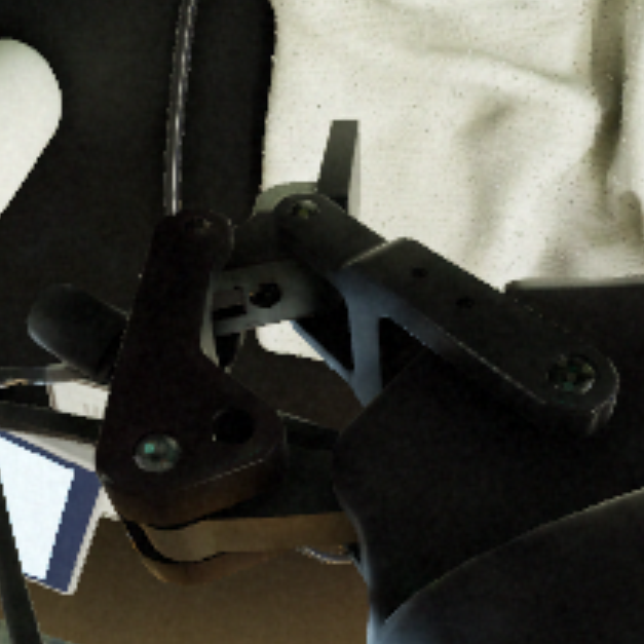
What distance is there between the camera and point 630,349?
0.09 meters

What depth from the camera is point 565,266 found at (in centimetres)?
33.3

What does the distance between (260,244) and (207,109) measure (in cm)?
21.1

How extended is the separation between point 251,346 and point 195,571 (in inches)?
12.67

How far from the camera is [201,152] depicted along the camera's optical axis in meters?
0.32

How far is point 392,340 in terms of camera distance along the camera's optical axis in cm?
10.2

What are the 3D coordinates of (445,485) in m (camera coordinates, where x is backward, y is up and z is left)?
(-0.073, -0.019, -0.013)

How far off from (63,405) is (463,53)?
15.03 inches

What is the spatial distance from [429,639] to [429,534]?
1.8cm

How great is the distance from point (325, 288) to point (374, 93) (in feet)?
0.60

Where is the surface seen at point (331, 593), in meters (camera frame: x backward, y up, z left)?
(-0.644, -0.285, -0.001)

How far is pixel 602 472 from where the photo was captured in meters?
0.07

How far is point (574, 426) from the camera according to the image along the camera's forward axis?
0.07m

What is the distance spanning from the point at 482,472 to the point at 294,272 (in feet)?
0.18

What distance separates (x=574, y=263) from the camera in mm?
328

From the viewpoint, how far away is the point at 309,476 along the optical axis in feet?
0.27

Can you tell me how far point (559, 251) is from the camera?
32.8 cm

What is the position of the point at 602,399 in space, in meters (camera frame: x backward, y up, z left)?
(-0.071, -0.010, -0.032)
